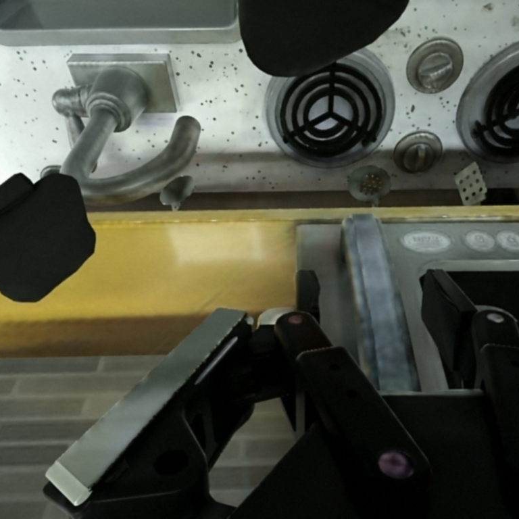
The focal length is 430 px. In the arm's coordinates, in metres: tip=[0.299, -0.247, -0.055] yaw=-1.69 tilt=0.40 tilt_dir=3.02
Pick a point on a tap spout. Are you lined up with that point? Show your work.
Tap spout: pixel (78, 169)
Where the gripper would land: (362, 253)
Error right in the picture ≈ -0.183 m
Error up in the picture ≈ -0.044 m, ignoring height (the point only appears above the landing spot because of the viewpoint)
Picture right, in the arm's axes = (cos(yaw), sin(yaw)) = (cos(-1.69), sin(-1.69)) = (-0.119, -0.993)
Picture up, in the arm's axes = (-sin(yaw), cos(yaw)) = (0.993, -0.119)
Move = error right · picture right + error up · picture up = -0.183 · (-0.119, -0.993) + (-0.044) · (0.993, -0.119) = (-0.022, 0.187) m
Target = tip + move = (0.299, -0.247) + (-0.022, 0.187) = (0.277, -0.060) m
Length of the move = √((-0.022)² + 0.187²) = 0.188 m
Lined up (within 0.02 m)? 0.188 ≥ 0.02, so no
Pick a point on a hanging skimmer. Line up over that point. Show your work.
Hanging skimmer: pixel (386, 186)
Where the gripper would land: (362, 253)
Error right in the picture ≈ 0.061 m
Error up in the picture ≈ -0.120 m, ignoring height (the point only appears above the landing spot because of the viewpoint)
Picture right, in the arm's axes = (cos(yaw), sin(yaw)) = (cos(-1.69), sin(-1.69)) = (-0.119, -0.993)
Picture up, in the arm's axes = (-sin(yaw), cos(yaw)) = (0.993, -0.119)
Move = error right · picture right + error up · picture up = 0.061 · (-0.119, -0.993) + (-0.120) · (0.993, -0.119) = (-0.126, -0.046) m
Target = tip + move = (0.299, -0.247) + (-0.126, -0.046) = (0.173, -0.293) m
Length of the move = √((-0.126)² + (-0.046)²) = 0.134 m
Lined up to begin with (within 0.02 m)? 0.134 ≥ 0.02, so no
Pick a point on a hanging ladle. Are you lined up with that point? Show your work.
Hanging ladle: pixel (171, 198)
Where the gripper would land: (362, 253)
Error right in the picture ≈ -0.152 m
Error up in the picture ≈ -0.132 m, ignoring height (the point only appears above the landing spot because of the viewpoint)
Picture right, in the arm's axes = (cos(yaw), sin(yaw)) = (cos(-1.69), sin(-1.69)) = (-0.119, -0.993)
Picture up, in the arm's axes = (-sin(yaw), cos(yaw)) = (0.993, -0.119)
Move = error right · picture right + error up · picture up = -0.152 · (-0.119, -0.993) + (-0.132) · (0.993, -0.119) = (-0.113, 0.167) m
Target = tip + move = (0.299, -0.247) + (-0.113, 0.167) = (0.186, -0.080) m
Length of the move = √((-0.113)² + 0.167²) = 0.202 m
Lined up (within 0.02 m)? 0.202 ≥ 0.02, so no
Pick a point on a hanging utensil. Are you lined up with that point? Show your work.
Hanging utensil: pixel (468, 191)
Where the gripper would land: (362, 253)
Error right in the picture ≈ 0.141 m
Error up in the picture ≈ -0.121 m, ignoring height (the point only appears above the landing spot because of the viewpoint)
Picture right, in the arm's axes = (cos(yaw), sin(yaw)) = (cos(-1.69), sin(-1.69)) = (-0.119, -0.993)
Picture up, in the arm's axes = (-sin(yaw), cos(yaw)) = (0.993, -0.119)
Move = error right · picture right + error up · picture up = 0.141 · (-0.119, -0.993) + (-0.121) · (0.993, -0.119) = (-0.137, -0.126) m
Target = tip + move = (0.299, -0.247) + (-0.137, -0.126) = (0.162, -0.373) m
Length of the move = √((-0.137)² + (-0.126)²) = 0.186 m
Lined up (within 0.02 m)? 0.186 ≥ 0.02, so no
